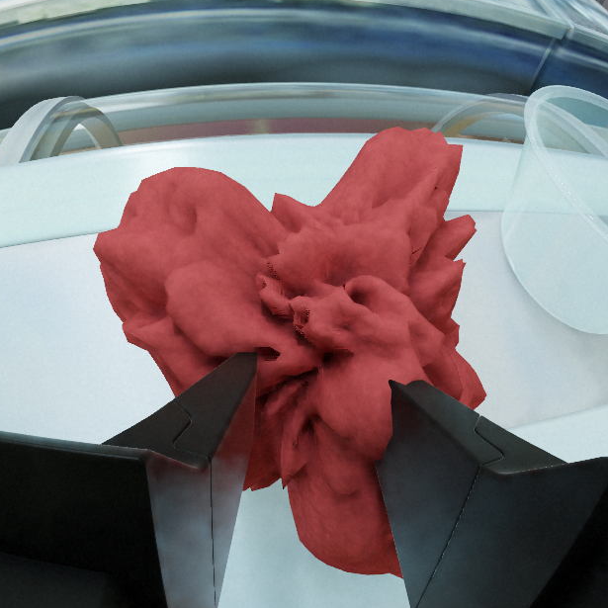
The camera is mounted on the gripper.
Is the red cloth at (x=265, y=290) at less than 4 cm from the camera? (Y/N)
N.
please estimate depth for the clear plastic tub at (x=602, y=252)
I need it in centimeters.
18.1
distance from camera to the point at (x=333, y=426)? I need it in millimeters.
95
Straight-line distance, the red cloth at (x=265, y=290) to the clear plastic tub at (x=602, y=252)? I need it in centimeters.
16.4
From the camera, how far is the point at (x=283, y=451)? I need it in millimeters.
108
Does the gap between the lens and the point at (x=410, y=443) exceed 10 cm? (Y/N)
N.
